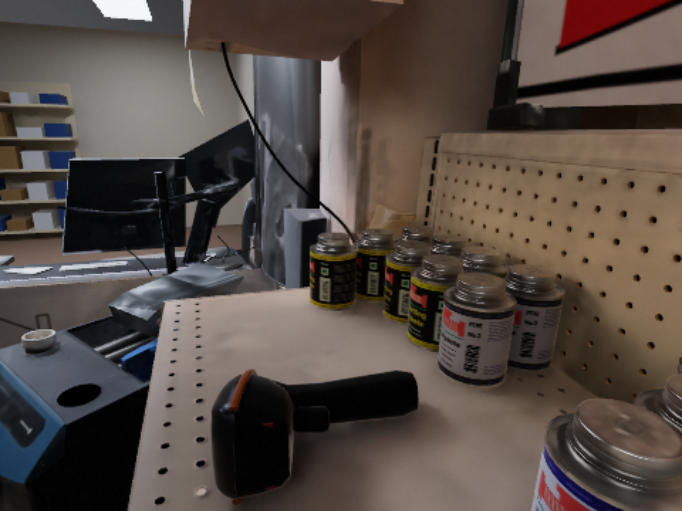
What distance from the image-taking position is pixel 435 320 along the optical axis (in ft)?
1.479

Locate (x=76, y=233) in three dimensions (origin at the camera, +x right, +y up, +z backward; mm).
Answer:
(-1081, 90, -1620)

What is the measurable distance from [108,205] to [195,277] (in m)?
0.619

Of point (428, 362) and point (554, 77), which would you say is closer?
point (428, 362)

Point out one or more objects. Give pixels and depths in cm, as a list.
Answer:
- dark label can (341,273): 54.9 cm

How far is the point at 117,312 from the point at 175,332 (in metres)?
0.821

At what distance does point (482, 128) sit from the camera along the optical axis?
0.739 meters

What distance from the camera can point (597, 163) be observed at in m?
0.394

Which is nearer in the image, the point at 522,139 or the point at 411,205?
the point at 522,139

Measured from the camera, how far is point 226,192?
1.788 m

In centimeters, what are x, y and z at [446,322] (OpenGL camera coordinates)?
(10.2, -6.5, -40.3)

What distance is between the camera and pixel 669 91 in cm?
39.7

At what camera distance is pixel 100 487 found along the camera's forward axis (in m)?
0.892

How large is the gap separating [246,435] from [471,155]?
1.551 ft

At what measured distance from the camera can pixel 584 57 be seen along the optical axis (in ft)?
1.507

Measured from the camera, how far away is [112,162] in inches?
62.77

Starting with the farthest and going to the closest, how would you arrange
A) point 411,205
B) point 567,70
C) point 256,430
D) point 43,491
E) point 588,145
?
point 43,491
point 411,205
point 567,70
point 588,145
point 256,430

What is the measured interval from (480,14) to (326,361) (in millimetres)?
614
